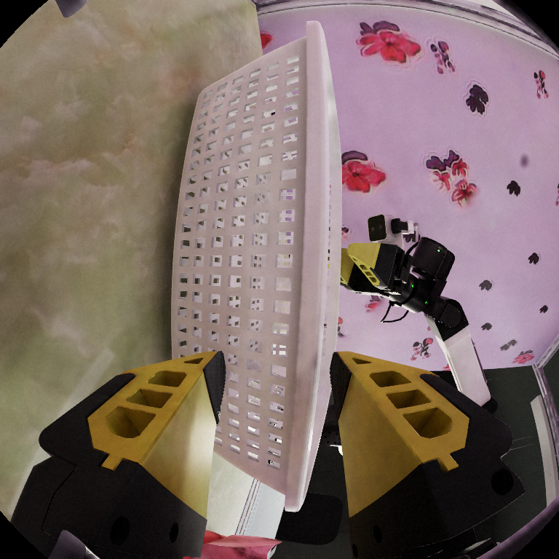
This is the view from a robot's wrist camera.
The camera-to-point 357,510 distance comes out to 52 millimetres.
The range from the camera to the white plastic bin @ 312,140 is 93 millimetres.
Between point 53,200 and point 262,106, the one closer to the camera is point 53,200.
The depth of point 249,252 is 121 millimetres.
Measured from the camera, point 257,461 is 121 millimetres away.
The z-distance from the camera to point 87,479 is 22 millimetres.
